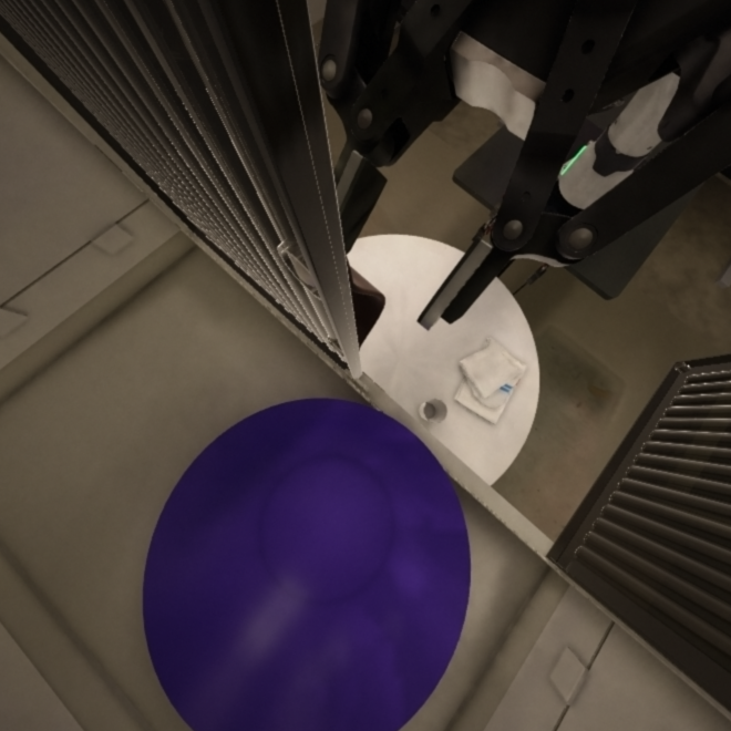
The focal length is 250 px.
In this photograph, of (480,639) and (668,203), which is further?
(480,639)

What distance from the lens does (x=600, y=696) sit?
130 mm

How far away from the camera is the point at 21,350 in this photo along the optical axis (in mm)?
232

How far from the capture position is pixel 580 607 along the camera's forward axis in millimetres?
163

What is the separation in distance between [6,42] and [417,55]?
0.589 ft

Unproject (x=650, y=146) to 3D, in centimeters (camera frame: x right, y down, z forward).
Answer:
(66.8, -50.5, 50.2)

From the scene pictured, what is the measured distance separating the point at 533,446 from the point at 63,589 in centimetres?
174.1

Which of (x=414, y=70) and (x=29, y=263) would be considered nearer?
(x=414, y=70)

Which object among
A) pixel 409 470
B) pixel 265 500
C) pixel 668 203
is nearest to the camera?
pixel 668 203

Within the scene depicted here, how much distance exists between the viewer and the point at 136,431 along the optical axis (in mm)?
239

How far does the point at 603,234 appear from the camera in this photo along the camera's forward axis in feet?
0.21

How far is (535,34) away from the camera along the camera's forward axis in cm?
5.9

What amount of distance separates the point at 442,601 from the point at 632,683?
0.326ft

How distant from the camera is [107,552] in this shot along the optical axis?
0.728 ft

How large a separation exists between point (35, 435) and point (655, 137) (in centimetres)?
110.1

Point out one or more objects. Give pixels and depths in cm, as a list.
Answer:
- white towels (467, 394): 73.8 cm
- purple dish (301, 507): 21.4 cm
- white towel (488, 361): 74.2 cm

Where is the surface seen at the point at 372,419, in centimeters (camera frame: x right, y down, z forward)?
(0.9, 3.9, 18.4)

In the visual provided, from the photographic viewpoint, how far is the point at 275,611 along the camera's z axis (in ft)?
0.64
